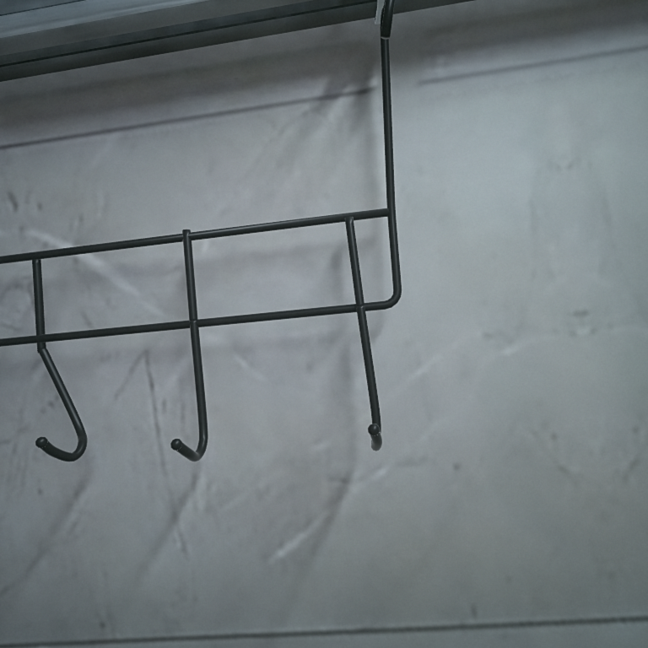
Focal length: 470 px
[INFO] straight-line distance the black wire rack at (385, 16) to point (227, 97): 87 mm
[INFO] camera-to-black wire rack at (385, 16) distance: 185 mm
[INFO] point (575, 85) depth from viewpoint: 217 mm
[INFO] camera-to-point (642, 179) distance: 214 mm
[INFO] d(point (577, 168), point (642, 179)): 29 mm
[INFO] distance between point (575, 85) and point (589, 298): 98 mm
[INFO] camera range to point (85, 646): 237 mm
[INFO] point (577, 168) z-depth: 217 mm
